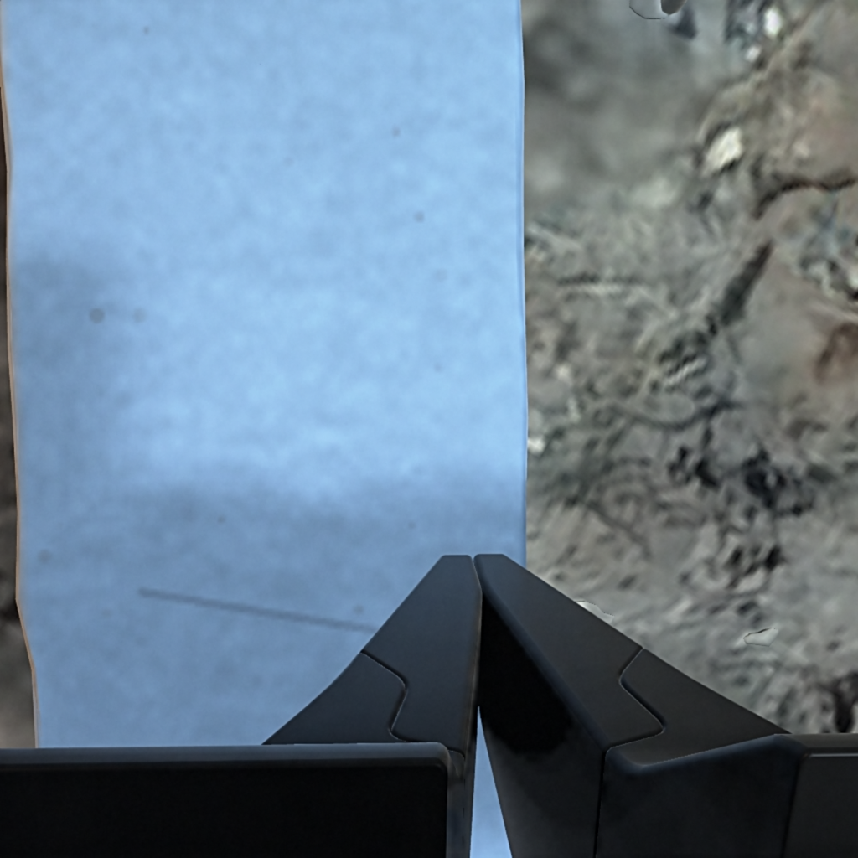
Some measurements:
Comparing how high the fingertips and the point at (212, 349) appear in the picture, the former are lower.
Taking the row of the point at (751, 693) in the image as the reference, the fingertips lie above it.
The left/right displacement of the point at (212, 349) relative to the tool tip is 45 mm to the left.
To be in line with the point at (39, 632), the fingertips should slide 79 mm to the left.
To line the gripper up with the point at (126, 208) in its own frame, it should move 60 mm to the left and 48 mm up.
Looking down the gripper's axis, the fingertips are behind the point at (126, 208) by 62 mm.
